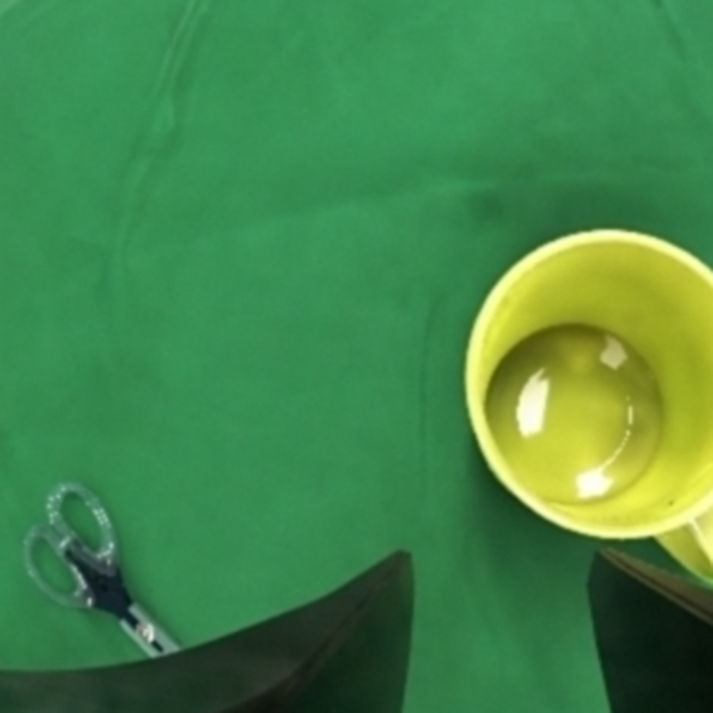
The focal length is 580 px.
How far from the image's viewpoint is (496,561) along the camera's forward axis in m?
0.226

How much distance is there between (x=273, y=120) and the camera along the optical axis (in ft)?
0.973

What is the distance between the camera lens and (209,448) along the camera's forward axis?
26.4 centimetres

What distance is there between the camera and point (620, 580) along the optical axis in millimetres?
77

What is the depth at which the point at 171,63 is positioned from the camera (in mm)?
321

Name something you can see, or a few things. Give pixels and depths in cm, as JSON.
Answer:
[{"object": "yellow green mug", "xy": [630, 429], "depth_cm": 22.1}, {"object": "scissors", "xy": [123, 604], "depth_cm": 25.4}]

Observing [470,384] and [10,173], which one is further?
[10,173]

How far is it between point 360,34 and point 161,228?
0.151m

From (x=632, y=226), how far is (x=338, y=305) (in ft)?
0.459

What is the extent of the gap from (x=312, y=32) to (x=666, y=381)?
26.6 cm

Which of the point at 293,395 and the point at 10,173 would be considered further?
the point at 10,173

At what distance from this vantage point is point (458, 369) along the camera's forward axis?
24.4cm

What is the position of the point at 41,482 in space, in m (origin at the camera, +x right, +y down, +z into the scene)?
(-0.175, 0.064, 0.285)

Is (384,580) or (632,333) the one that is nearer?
(384,580)

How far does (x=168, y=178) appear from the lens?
302 mm

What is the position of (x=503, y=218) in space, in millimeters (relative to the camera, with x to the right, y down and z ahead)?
(64, -62, 250)

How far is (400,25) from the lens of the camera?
0.968 ft

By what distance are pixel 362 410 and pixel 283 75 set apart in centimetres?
19.3
